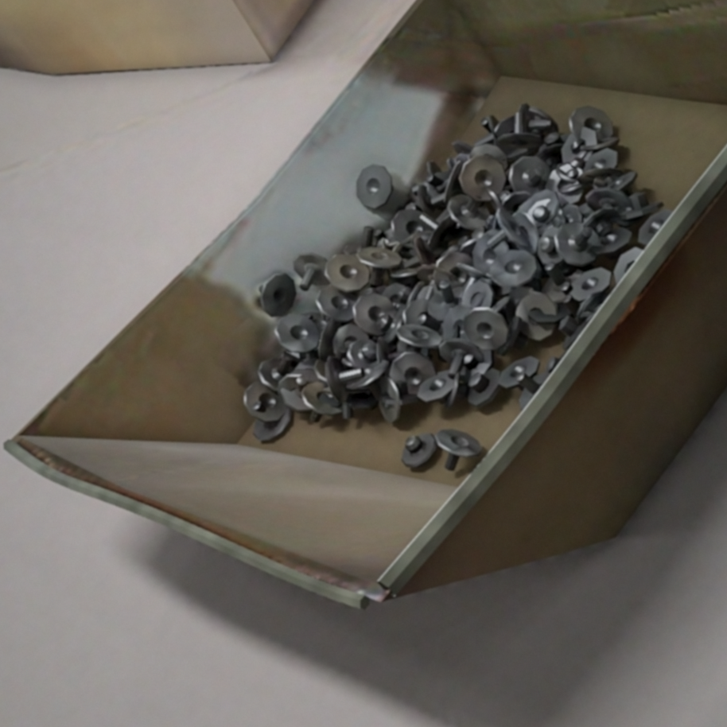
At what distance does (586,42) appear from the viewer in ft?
1.99

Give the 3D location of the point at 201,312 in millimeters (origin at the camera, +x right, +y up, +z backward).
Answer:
(-32, 10, -607)

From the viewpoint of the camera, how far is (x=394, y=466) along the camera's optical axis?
22.55 inches

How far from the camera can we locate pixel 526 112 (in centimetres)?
60.5

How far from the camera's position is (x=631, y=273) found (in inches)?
19.67

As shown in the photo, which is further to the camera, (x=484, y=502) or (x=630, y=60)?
(x=630, y=60)

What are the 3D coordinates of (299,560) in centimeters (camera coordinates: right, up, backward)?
(-1.0, -3.2, -50.2)

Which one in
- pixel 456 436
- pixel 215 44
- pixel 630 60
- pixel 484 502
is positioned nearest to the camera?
pixel 484 502

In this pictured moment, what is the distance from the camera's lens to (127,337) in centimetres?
60.2

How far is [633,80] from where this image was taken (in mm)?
602

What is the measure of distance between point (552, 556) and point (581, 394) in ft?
0.11

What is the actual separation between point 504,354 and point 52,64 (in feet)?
0.71

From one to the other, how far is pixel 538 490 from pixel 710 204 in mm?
54

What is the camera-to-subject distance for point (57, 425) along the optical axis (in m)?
0.59

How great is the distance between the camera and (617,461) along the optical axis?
0.52m

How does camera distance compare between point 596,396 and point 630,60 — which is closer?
point 596,396
